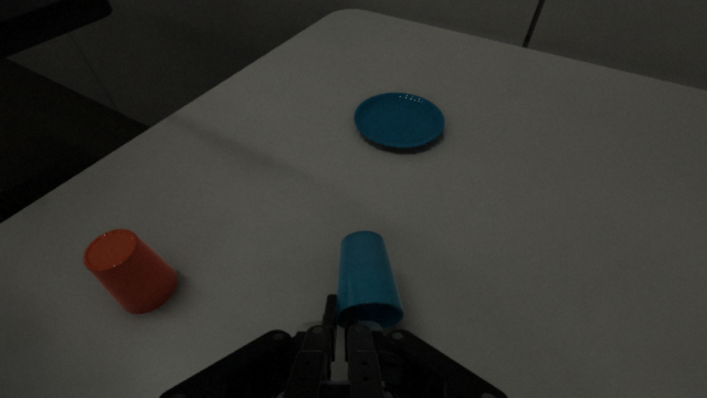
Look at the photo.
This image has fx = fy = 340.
Query: How long does the orange cup at (154,281) measure from end to end? Answer in cm. Roughly is fine. Just the number.
Result: 6
Query: What's the straight distance from the orange cup at (154,281) over to the blue cup at (361,281)? Answer in cm. Roughly is fine. Just the number.
Result: 14
